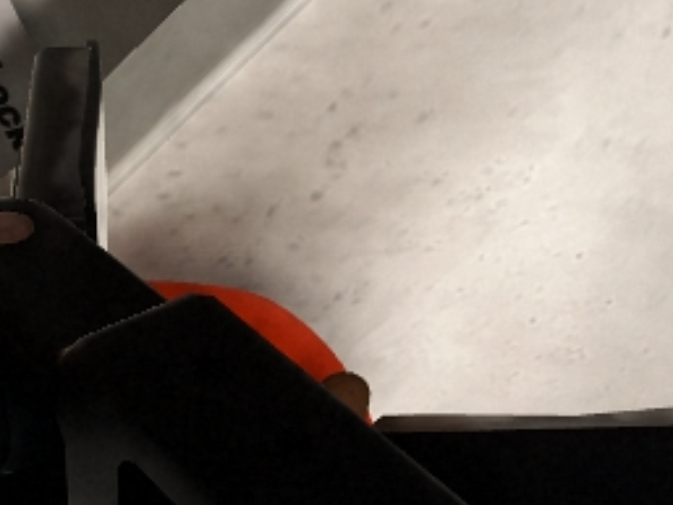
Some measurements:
For this image, determine the depth of point (x=501, y=19). I need it in centimetres. No need to be exact.

Approx. 28 cm.

Quick one: depth of point (x=255, y=85)? I need it in centimetres. No need to be exact.

Approx. 27 cm.

Could you tell me how far apart point (x=320, y=45) and point (x=514, y=58) really are? I need it in centimetres. No need to be exact.

Approx. 4 cm.

Camera-to-point (x=320, y=45) range? I need it in centimetres. No need to be exact.

Approx. 27 cm.

What's the straight distance from point (x=45, y=302) over to point (x=501, y=19)? I need it in centimetres. No need to be exact.

Approx. 19 cm.

Order point (x=45, y=302) and point (x=645, y=32) by distance to the camera: which is closest?

Point (x=45, y=302).

From the camera, how far is point (x=119, y=176)? I need it in centimetres. No need to be exact.

Approx. 27 cm.

